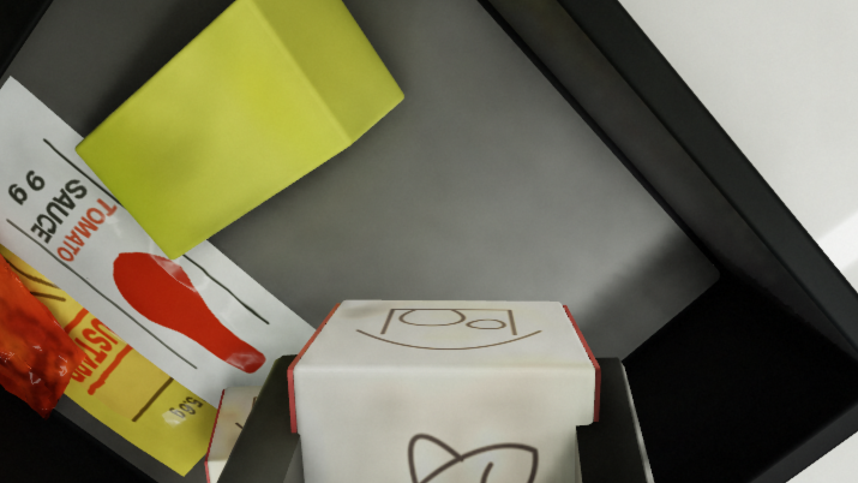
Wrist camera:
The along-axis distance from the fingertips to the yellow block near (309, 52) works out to 6.9 centimetres.
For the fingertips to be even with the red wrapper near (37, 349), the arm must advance 7.4 centimetres.
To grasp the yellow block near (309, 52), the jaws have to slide left.
